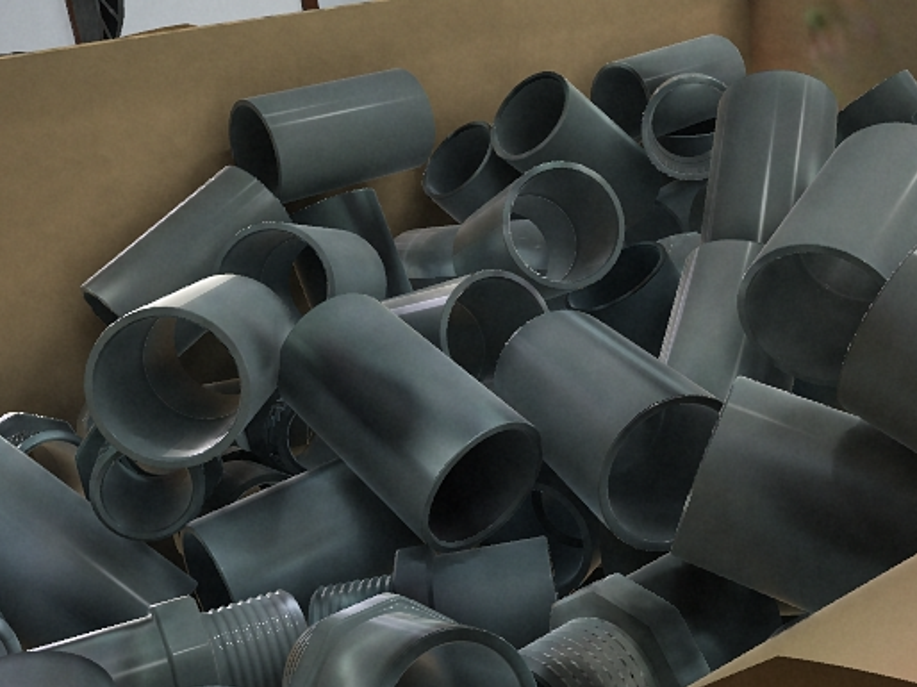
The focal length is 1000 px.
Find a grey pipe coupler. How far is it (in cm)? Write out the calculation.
Location: (325, 156)
Opposite edges: (233, 156), (433, 117)
Apparent size = √((433 − 233)² + (156 − 117)²) = 204 px
Real size ≈ 5.5 cm
Depth = focal length × real size ÷ apparent size = 1000 × 5.5 ÷ 204 = 27.0 cm
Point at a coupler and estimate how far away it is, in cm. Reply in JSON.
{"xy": [434, 473], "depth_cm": 16.5}
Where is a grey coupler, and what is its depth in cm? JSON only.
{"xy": [586, 243], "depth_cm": 23.6}
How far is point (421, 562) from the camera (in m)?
0.173
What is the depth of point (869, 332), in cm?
11.6
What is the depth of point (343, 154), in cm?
25.8
